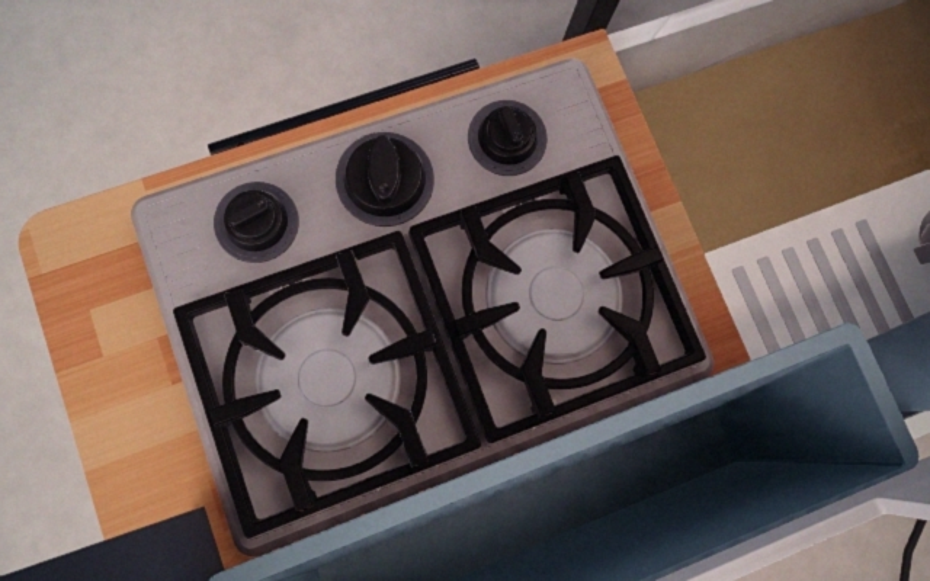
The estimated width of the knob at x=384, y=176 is 4.7 cm.
